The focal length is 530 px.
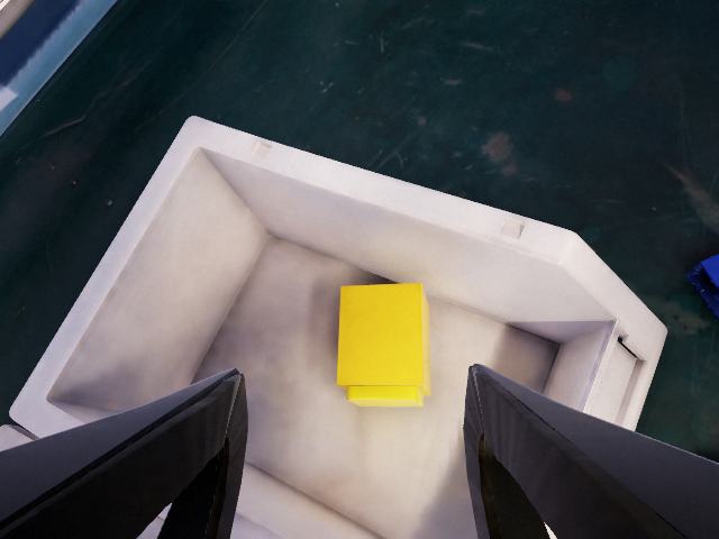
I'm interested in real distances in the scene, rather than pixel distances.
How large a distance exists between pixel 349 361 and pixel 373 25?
0.20 metres

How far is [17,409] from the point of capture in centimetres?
16.9

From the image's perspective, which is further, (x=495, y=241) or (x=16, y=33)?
(x=16, y=33)

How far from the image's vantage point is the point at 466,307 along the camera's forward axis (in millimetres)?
225

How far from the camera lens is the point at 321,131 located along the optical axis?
278mm

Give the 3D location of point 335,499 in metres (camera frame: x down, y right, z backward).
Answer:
(0.091, -0.010, -0.211)

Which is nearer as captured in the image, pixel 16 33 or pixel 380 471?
pixel 380 471

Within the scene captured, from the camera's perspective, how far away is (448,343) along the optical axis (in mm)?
222

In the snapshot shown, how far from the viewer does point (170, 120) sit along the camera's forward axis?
30.3 centimetres

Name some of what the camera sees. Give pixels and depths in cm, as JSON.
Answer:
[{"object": "yellow toy brick", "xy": [390, 327], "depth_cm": 19.8}]

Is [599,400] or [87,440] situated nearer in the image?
[87,440]

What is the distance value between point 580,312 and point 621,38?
163 millimetres

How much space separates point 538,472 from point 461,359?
159 millimetres

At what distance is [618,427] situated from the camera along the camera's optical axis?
64 millimetres

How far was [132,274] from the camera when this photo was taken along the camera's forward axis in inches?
7.22

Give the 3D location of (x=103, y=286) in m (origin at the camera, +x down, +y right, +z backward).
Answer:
(0.006, -0.086, -0.178)

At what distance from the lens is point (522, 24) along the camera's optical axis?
27.5cm

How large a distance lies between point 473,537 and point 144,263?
0.512 feet
